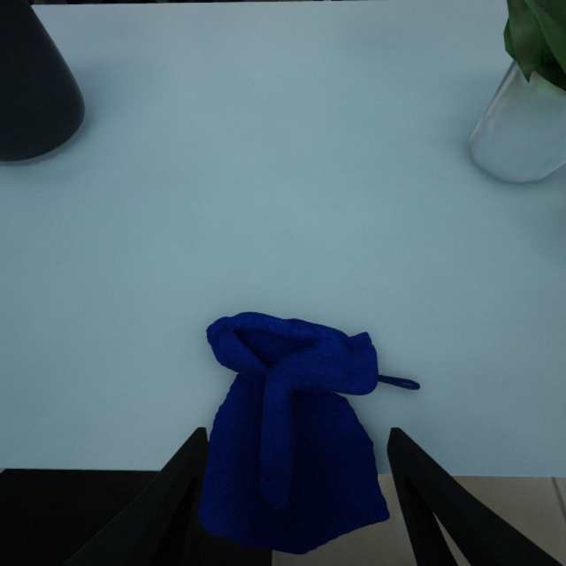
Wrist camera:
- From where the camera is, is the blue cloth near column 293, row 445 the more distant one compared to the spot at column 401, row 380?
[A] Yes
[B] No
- [B]
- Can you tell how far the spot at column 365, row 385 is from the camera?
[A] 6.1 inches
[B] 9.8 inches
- [A]
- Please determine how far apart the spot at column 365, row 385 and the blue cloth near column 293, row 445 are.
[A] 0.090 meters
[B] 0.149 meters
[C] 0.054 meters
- [C]
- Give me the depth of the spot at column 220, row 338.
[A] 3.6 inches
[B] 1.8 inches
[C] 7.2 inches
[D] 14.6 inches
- [C]
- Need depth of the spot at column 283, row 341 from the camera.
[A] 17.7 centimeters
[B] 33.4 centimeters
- [A]
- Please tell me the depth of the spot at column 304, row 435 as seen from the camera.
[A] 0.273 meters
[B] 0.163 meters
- [B]
